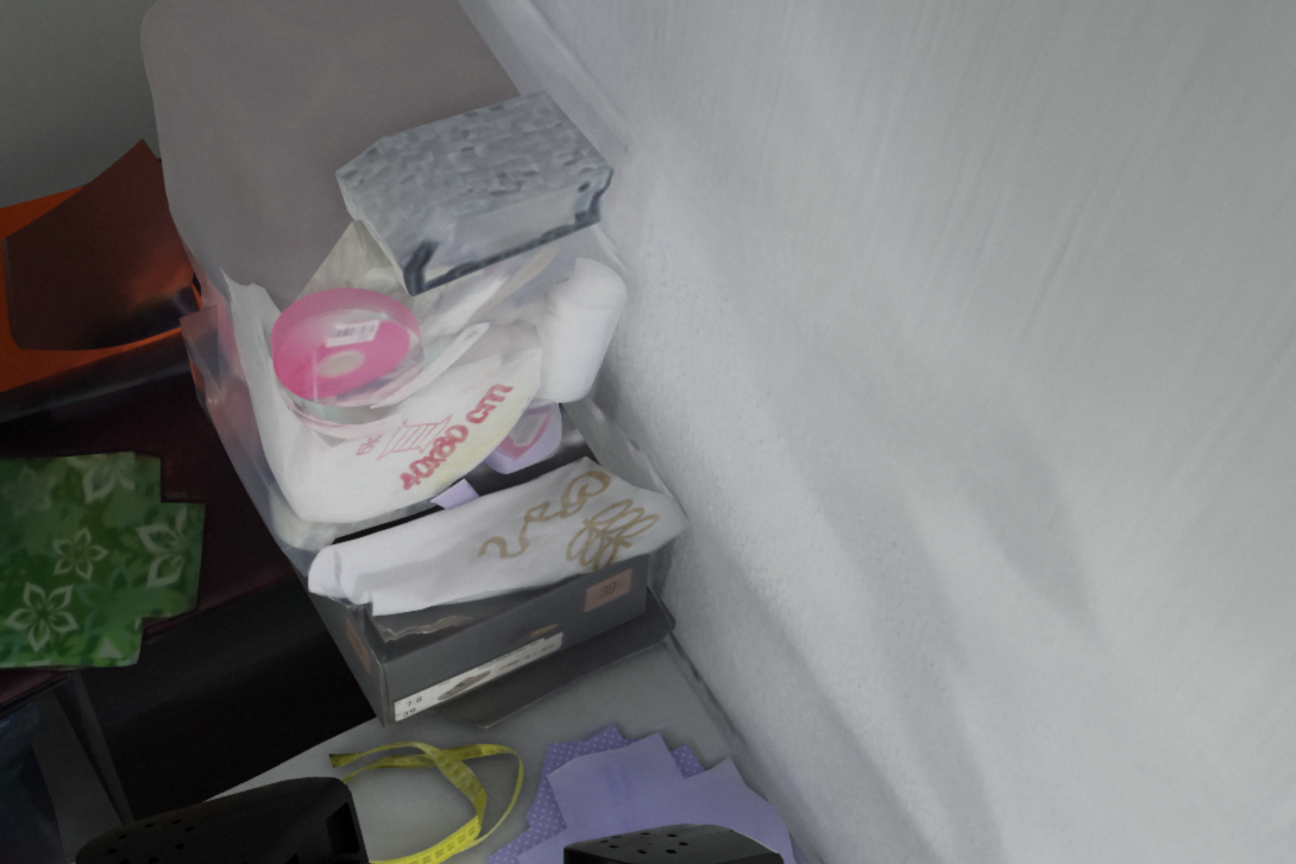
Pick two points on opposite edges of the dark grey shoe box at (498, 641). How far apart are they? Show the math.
True size ≈ 26.4 cm
Edges: (336, 644), (663, 639)
Apparent size = √((663 - 336)² + (644 - 639)²) = 327 px
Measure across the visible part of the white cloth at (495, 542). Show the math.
True size ≈ 25.7 cm
Edges: (322, 596), (656, 493)
Apparent size = √((656 - 322)² + (596 - 493)²) = 350 px
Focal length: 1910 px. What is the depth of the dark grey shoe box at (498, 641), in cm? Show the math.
Distance = focal length · true size / apparent size = 1910 · 26.4 / 327 = 154.2 cm
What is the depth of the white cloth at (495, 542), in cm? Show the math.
Distance = focal length · true size / apparent size = 1910 · 25.7 / 350 = 140.2 cm
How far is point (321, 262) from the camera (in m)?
1.28
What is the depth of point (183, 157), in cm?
132.9
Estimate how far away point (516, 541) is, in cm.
141.3
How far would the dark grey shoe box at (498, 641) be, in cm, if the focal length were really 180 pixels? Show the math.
Distance = focal length · true size / apparent size = 180 · 26.4 / 327 = 14.5 cm
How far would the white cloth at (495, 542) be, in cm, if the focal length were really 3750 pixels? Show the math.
Distance = focal length · true size / apparent size = 3750 · 25.7 / 350 = 275.4 cm
